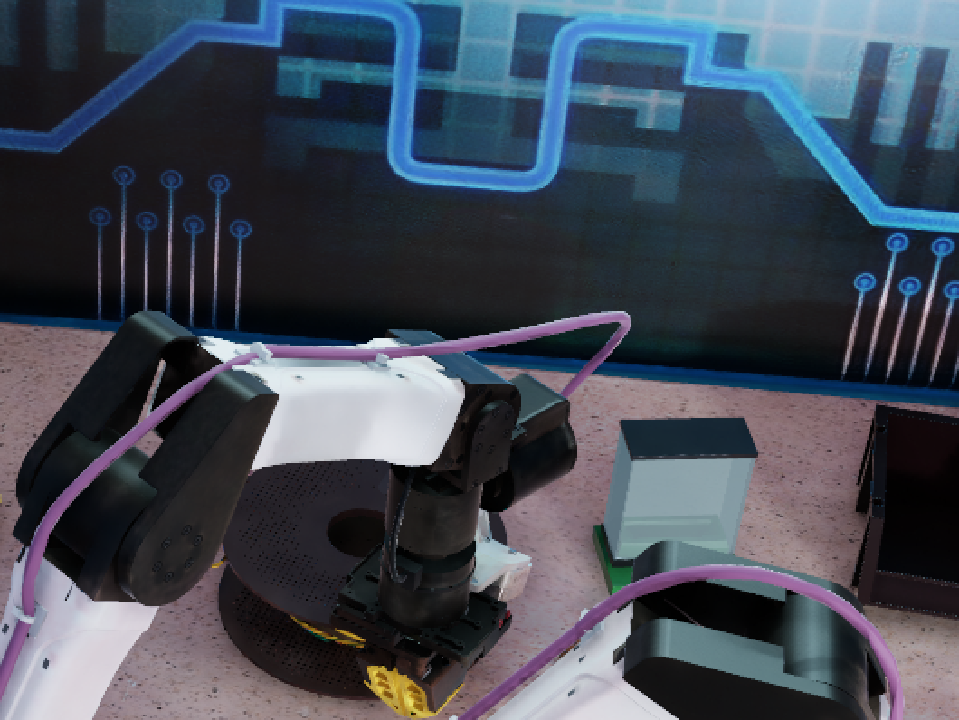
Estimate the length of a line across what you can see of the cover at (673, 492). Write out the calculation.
Physical size ~ 10.0 cm
Opposite edges: (610, 492), (747, 492)
Apparent size = 747 - 610 = 137 px
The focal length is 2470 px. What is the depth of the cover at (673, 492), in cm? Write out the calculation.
Depth = focal length * physical size / apparent size = 2470 * 10.0 / 137 = 180.3 cm
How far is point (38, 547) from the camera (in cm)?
124.0
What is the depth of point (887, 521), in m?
1.907
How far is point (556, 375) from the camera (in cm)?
200.4
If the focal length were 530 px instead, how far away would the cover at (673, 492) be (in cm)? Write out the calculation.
Depth = focal length * physical size / apparent size = 530 * 10.0 / 137 = 38.7 cm
